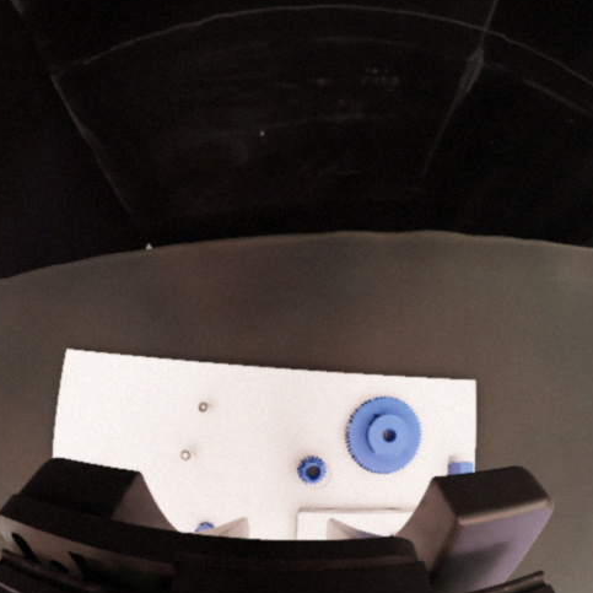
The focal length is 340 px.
pixel column 511, row 244 range from camera: 33 cm
pixel column 324, row 273 ↔ pixel column 52, row 280 distance: 29 cm
farther one between pixel column 77, row 360 and pixel column 373, row 516: Pixel column 77, row 360
